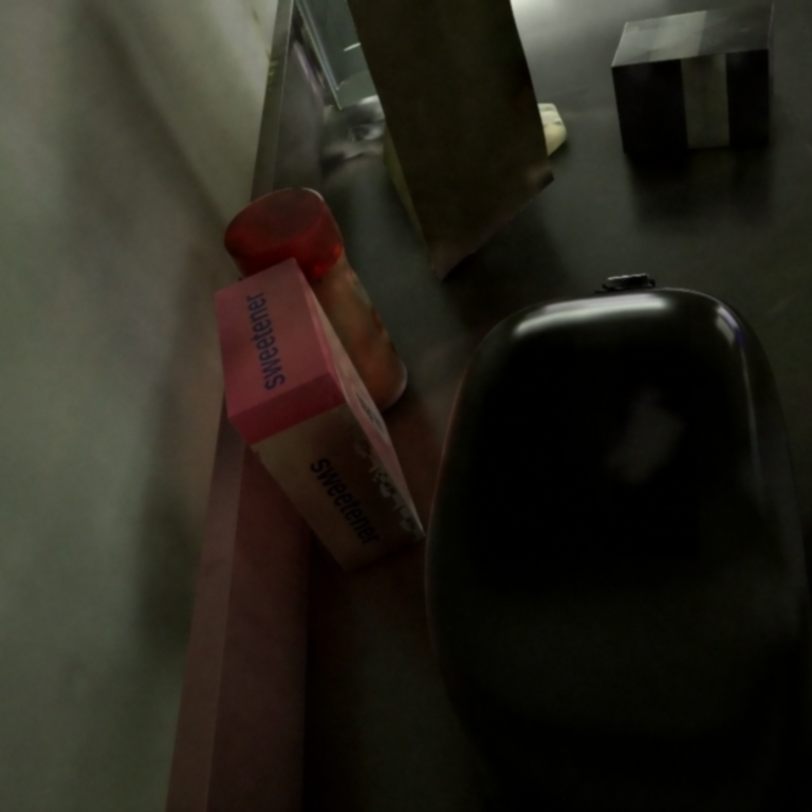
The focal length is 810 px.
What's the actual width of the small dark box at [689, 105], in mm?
132
